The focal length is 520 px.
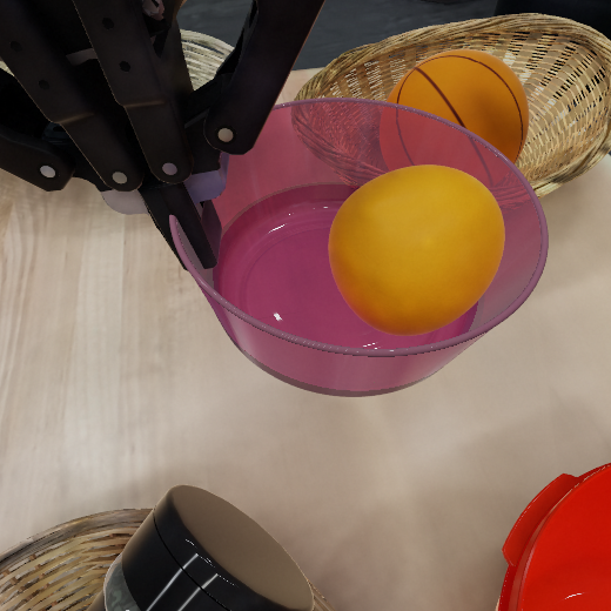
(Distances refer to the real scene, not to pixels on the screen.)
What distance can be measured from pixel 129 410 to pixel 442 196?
7.31 inches

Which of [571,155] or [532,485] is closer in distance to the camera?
[532,485]

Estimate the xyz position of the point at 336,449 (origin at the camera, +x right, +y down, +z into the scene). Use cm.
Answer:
(1.5, 6.9, 24.6)

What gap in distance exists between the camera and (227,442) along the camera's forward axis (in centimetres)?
24.7

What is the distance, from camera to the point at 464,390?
26.7cm

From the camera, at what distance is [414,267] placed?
0.505 feet

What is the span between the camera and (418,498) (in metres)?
0.231

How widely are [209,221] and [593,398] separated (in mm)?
213

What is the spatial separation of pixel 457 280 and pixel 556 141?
0.272 meters

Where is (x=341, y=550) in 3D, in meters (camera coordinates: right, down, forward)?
(0.015, 0.103, 0.216)

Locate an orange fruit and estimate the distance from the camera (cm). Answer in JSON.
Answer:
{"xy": [393, 263], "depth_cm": 15.5}

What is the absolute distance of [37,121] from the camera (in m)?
0.154

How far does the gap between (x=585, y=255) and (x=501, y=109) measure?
108mm

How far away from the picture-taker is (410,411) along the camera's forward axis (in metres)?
0.259

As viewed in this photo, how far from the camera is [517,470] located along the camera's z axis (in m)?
0.240

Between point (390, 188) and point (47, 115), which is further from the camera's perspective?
point (390, 188)

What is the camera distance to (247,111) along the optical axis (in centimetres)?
13.0

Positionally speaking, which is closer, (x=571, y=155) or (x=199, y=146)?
(x=199, y=146)
